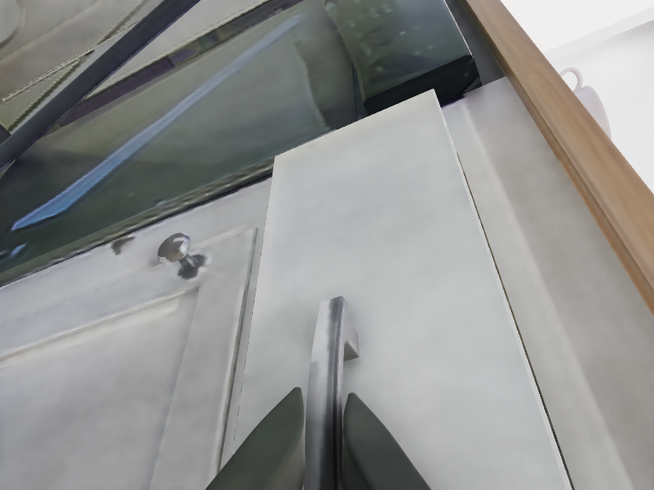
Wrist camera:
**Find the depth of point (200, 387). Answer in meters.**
Measured from the camera, point (200, 387) is 0.311 meters away.

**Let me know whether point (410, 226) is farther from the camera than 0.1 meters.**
yes

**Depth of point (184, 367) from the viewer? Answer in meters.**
Relative to the camera, point (184, 367) sits at a depth of 0.330 meters.

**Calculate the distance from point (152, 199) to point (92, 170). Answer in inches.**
As the crow flies, point (152, 199) to point (92, 170) is 8.2 inches.

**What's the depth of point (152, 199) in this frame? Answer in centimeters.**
Relative to the camera, point (152, 199) sits at a depth of 51.1 centimeters.

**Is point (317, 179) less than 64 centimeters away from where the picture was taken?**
yes

